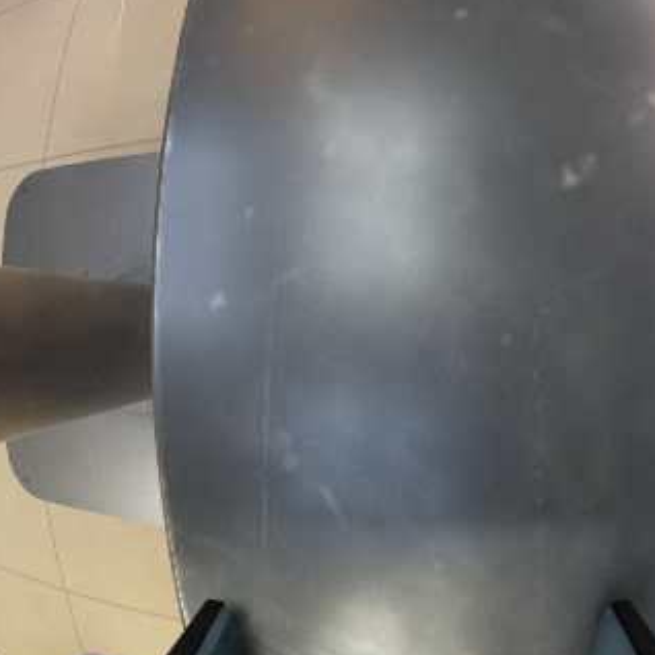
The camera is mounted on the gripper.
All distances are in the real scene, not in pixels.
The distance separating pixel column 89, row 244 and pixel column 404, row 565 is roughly 71.6cm.
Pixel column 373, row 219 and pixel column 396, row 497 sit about 5.7cm from each other.
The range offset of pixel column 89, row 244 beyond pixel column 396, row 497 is 58.5cm.
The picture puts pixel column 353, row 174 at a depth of 9.8cm.
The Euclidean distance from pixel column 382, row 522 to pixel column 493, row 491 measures 2.4cm.
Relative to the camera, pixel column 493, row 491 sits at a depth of 9.4cm.
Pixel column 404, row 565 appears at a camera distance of 9.8cm.
